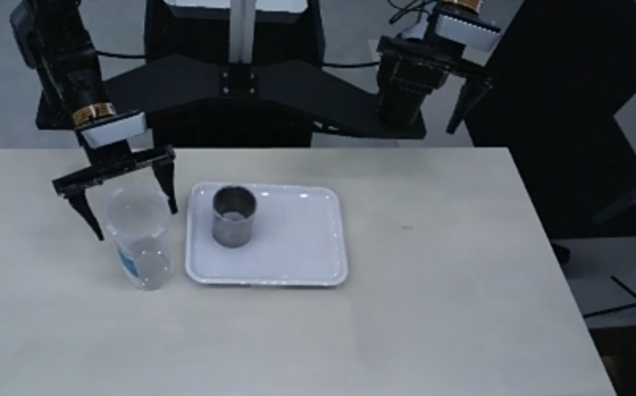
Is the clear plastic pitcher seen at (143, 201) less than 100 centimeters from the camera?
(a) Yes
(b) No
a
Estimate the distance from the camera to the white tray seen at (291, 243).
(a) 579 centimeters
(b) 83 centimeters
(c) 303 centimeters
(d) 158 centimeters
b
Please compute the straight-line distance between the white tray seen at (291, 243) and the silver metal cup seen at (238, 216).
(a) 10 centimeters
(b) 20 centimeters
a
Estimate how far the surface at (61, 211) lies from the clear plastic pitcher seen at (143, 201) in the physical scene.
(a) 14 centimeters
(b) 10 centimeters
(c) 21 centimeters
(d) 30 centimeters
c
